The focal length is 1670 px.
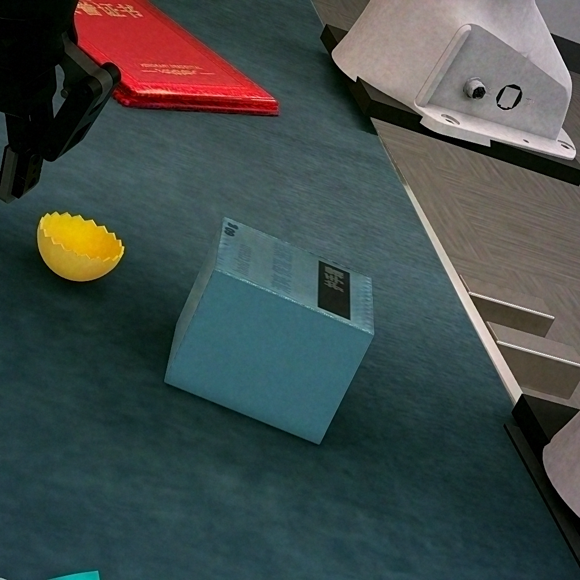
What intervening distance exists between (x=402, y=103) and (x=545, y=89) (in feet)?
0.42

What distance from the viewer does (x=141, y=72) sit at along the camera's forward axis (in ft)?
3.95

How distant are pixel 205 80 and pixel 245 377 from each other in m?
0.46

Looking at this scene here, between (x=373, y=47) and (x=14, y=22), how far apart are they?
0.58m

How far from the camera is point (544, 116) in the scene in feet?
4.58

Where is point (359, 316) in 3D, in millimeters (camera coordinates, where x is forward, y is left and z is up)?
(835, -35, -13)

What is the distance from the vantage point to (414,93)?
1.34 m

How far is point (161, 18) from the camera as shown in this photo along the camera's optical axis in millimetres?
1344

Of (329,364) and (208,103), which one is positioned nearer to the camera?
(329,364)

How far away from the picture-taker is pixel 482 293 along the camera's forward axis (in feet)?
4.04

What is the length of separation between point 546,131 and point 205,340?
65.1 cm

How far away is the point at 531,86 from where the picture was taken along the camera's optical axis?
1.38 metres

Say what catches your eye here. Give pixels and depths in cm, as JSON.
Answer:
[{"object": "blue box", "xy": [271, 342], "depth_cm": 82.8}, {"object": "yellow scalloped small cup", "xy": [80, 261], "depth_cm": 87.5}]

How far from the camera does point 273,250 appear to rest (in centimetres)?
86.3

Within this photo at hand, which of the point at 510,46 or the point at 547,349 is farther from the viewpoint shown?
the point at 510,46

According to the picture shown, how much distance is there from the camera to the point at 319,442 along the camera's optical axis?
2.784 ft

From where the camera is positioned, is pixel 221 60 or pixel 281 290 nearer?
pixel 281 290

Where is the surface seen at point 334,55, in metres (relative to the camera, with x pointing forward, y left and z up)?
(1.396, -0.037, 0.195)
